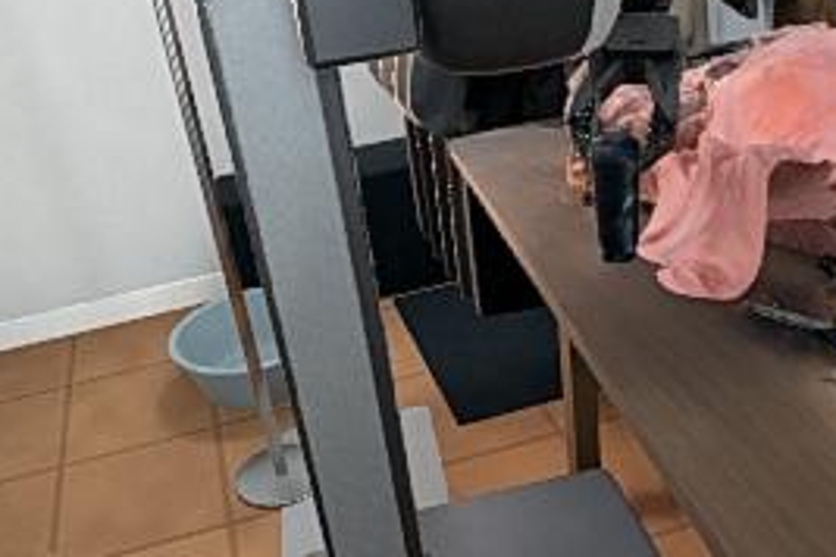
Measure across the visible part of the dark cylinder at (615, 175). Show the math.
Physical span ≈ 13.7 cm
Edges: (615, 125), (615, 262)
Apparent span = 262 − 125 = 137 px
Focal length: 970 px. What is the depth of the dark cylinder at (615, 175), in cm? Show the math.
Distance from the camera = focal length × physical span / apparent span = 970 × 13.7 / 137 = 97.0 cm
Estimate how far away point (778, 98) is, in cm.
111.8
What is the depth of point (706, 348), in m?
0.912
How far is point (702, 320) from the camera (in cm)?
95.6
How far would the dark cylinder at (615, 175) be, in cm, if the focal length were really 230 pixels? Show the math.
Distance from the camera = focal length × physical span / apparent span = 230 × 13.7 / 137 = 23.0 cm
